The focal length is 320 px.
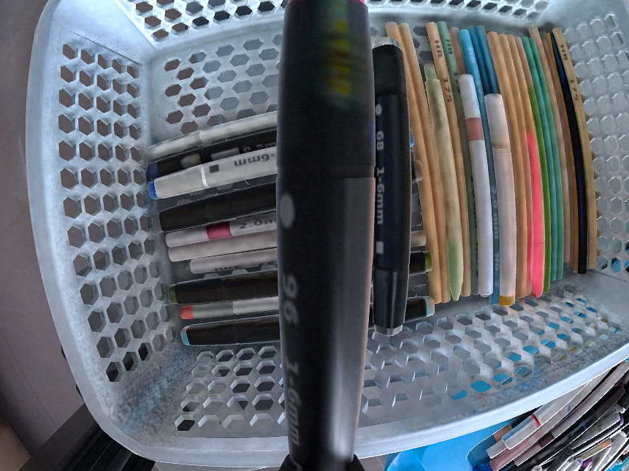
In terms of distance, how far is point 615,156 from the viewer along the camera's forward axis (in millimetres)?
136

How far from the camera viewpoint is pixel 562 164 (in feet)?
0.556

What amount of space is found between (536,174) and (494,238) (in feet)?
0.171

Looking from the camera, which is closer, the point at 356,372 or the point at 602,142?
the point at 356,372

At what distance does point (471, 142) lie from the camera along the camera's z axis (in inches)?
6.37

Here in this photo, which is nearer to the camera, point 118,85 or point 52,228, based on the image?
point 52,228

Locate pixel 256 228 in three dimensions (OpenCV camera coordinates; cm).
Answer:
(-3.2, -0.4, 17.1)

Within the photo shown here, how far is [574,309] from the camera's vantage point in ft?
0.510

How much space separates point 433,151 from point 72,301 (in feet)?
0.658

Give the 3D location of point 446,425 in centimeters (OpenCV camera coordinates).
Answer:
(5.8, 8.3, 11.3)

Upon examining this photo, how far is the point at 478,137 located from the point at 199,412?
0.212 meters

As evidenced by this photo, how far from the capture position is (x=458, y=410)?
0.117 metres

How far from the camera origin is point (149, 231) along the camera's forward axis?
0.167m

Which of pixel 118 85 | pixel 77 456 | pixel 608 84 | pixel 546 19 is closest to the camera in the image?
pixel 608 84

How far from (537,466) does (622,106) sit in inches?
12.77

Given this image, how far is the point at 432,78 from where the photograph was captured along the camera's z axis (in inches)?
6.41

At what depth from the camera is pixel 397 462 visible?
20.0 centimetres
